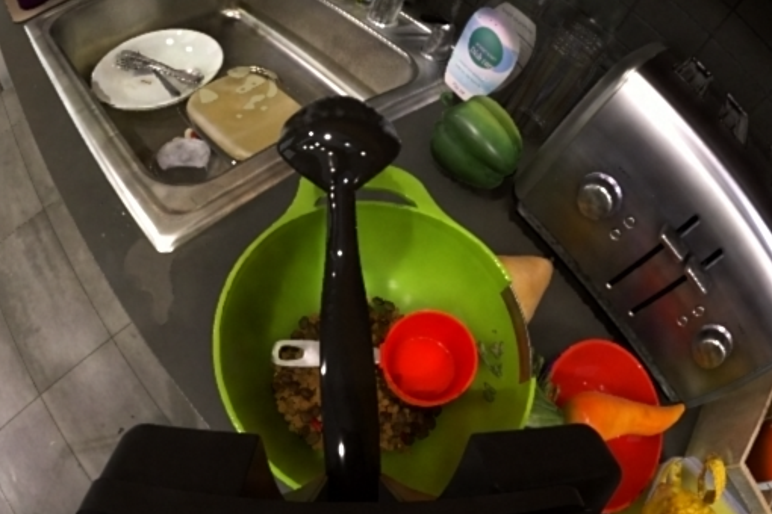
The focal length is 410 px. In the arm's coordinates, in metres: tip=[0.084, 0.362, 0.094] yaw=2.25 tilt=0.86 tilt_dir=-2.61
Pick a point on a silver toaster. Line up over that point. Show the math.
Silver toaster: at (638, 177)
Where the gripper would land: (323, 474)
Error right in the image ≈ 0.225 m
Error up in the image ≈ 0.192 m
Image right, in the arm's axes = (cos(yaw), sin(yaw)) = (cos(2.25), sin(2.25)) = (-0.628, 0.778)
Image up, in the arm's axes = (-sin(yaw), cos(yaw)) = (-0.778, -0.628)
Move = error right × image right + error up × image up = 0.225 × (-0.628, 0.778) + 0.192 × (-0.778, -0.628) = (-0.291, 0.054) m
Target = tip + move = (0.084, 0.362) + (-0.291, 0.054) = (-0.207, 0.416) m
Distance to move = √((-0.291)² + 0.054²) = 0.296 m
Lined up before moving (within 0.02 m)? 0.296 ≥ 0.02, so no
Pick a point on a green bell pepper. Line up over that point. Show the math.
Green bell pepper: at (463, 148)
Where the gripper would land: (323, 474)
Error right in the image ≈ 0.118 m
Error up in the image ≈ 0.267 m
Image right, in the arm's axes = (cos(yaw), sin(yaw)) = (cos(2.25), sin(2.25)) = (-0.628, 0.778)
Image up, in the arm's axes = (-sin(yaw), cos(yaw)) = (-0.778, -0.628)
Move = error right × image right + error up × image up = 0.118 × (-0.628, 0.778) + 0.267 × (-0.778, -0.628) = (-0.282, -0.076) m
Target = tip + move = (0.084, 0.362) + (-0.282, -0.076) = (-0.198, 0.286) m
Distance to move = √((-0.282)² + (-0.076)²) = 0.292 m
Lined up before moving (within 0.02 m)? 0.292 ≥ 0.02, so no
